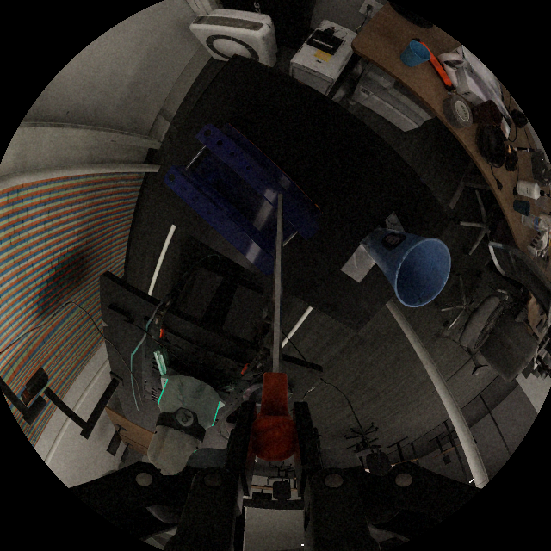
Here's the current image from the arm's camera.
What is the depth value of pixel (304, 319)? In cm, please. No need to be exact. ~159 centimeters.
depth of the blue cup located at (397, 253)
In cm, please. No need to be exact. ~21 centimeters.
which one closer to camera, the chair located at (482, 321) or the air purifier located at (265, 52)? The air purifier.
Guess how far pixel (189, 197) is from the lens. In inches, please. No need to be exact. ~9 inches.
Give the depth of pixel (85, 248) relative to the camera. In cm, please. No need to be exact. ~79 centimeters.
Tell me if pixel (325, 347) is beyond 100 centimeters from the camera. Yes.
